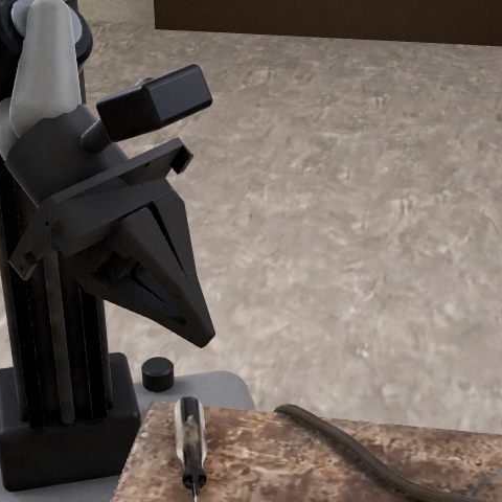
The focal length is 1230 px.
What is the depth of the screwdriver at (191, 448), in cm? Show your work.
Real span ≈ 1.7 cm
Endpoints: (176, 450), (206, 447)
Span in pixels = √((206 − 176)² + (450 − 447)²) = 30 px
Distance from the camera = focal length × real span ÷ span in pixels = 1230 × 1.7 ÷ 30 = 69.7 cm
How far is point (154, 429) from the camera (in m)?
0.748
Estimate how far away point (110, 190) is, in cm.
64.8
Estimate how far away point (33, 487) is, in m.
1.378
